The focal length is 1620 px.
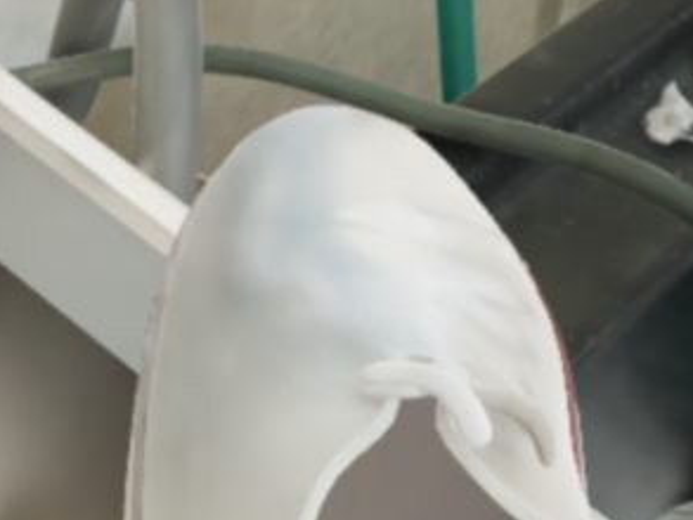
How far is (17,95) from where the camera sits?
42.1 cm

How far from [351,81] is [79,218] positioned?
10.94 inches

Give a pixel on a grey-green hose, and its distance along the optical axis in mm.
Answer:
(445, 117), 659 mm

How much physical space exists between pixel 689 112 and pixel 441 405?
0.550m

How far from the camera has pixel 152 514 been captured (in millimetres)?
248

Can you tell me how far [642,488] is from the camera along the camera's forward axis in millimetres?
779

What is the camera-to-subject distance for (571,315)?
64.3cm

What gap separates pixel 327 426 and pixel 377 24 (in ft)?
3.325

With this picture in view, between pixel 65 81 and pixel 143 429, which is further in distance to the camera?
pixel 65 81

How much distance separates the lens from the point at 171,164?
0.610 metres

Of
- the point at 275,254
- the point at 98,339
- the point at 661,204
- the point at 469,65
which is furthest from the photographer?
the point at 469,65

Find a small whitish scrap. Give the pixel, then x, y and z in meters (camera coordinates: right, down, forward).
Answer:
(679, 117), at (0.152, -0.065, 0.736)

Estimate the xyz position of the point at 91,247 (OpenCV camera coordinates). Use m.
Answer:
(-0.063, -0.003, 0.403)

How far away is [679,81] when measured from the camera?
765 millimetres

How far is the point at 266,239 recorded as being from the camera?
0.269m

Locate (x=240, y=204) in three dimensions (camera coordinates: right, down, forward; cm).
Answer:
(-1.9, -1.0, 28.3)

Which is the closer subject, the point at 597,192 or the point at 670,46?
the point at 597,192

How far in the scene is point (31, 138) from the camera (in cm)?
41.7
